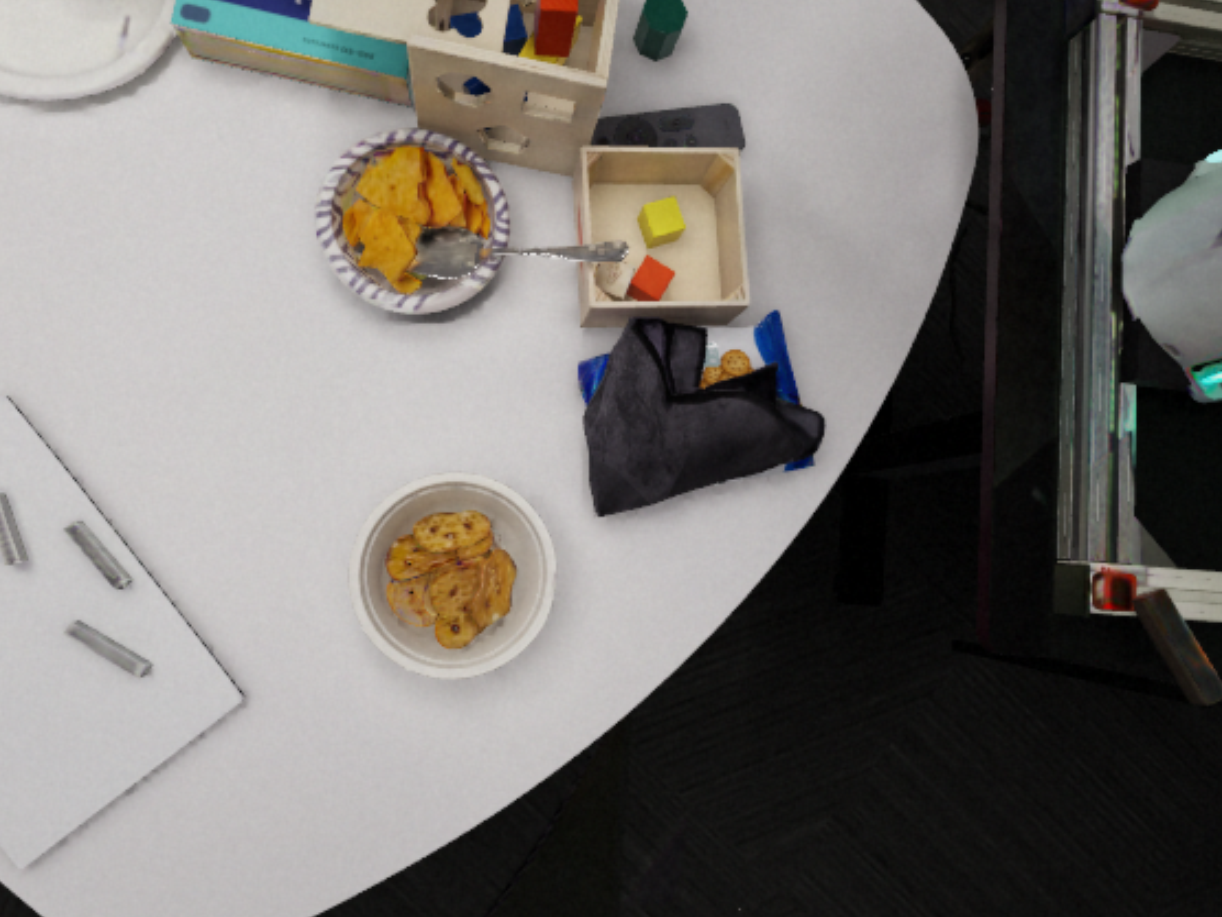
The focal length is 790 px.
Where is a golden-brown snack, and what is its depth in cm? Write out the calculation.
Position in the image: (502, 568)
Endpoints: (485, 626), (506, 552)
Apparent span = sqrt((506 - 485)^2 + (626 - 552)^2) = 77 px
Real span ≈ 6.0 cm
Distance from the camera = focal length * real span / apparent span = 790 * 6.0 / 77 = 61.6 cm
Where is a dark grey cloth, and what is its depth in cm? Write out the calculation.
Position in the image: (642, 385)
Endpoints: (667, 321), (714, 483)
Apparent span = sqrt((714 - 667)^2 + (483 - 321)^2) = 169 px
Real span ≈ 14.0 cm
Distance from the camera = focal length * real span / apparent span = 790 * 14.0 / 169 = 65.4 cm
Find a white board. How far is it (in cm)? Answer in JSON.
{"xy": [71, 713], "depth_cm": 59.4}
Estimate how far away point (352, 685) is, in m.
0.631
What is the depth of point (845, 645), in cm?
149.3
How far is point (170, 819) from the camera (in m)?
0.607
